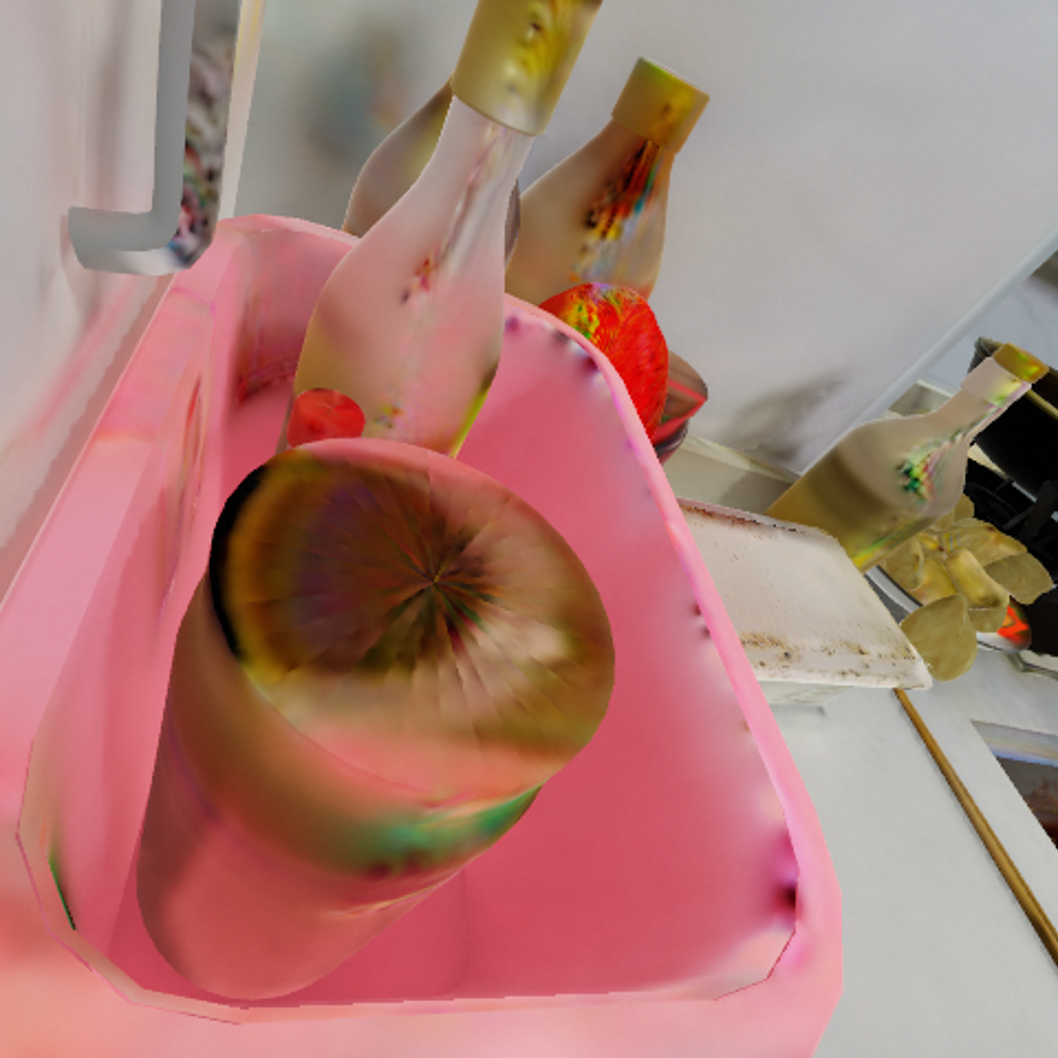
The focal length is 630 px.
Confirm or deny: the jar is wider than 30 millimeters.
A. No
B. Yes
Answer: B
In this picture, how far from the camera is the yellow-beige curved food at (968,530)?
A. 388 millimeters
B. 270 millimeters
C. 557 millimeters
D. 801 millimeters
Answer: C
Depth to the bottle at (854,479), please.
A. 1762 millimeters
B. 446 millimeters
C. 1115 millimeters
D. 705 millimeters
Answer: B
